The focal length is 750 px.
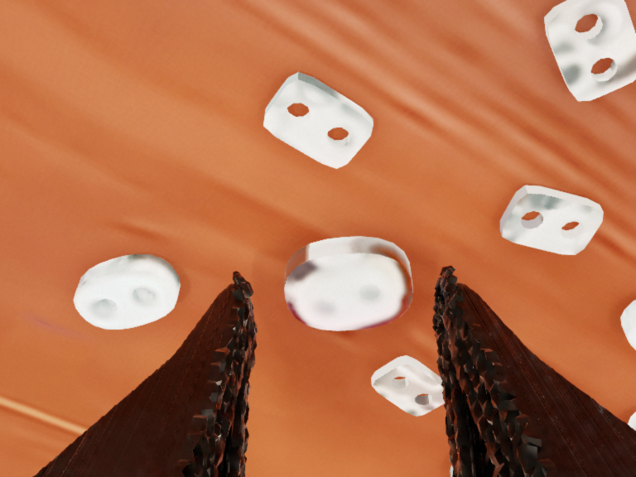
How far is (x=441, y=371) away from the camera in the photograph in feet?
0.492

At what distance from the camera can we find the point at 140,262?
0.153 metres

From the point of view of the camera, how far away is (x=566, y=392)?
10.6 cm

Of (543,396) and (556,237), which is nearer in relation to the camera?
(543,396)

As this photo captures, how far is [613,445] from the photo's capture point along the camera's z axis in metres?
0.094

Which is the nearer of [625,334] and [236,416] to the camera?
[236,416]

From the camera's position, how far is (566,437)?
0.095 meters

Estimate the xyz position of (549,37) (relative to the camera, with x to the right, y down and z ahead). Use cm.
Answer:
(3.8, -3.3, 12.2)

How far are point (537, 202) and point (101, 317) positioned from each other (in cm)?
9.3

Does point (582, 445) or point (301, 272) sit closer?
point (582, 445)

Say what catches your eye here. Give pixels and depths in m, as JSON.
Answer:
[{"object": "white rectangular block", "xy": [584, 84], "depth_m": 0.126}, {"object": "white oval component", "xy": [318, 279], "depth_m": 0.152}, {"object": "white oval disc", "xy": [100, 298], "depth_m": 0.156}]

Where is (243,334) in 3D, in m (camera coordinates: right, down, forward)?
(-0.014, 0.017, 0.136)

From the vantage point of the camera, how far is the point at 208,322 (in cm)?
12.8

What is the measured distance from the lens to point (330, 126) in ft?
0.434

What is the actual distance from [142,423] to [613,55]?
94 mm

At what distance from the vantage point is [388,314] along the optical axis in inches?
6.21

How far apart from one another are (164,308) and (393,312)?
1.91 inches
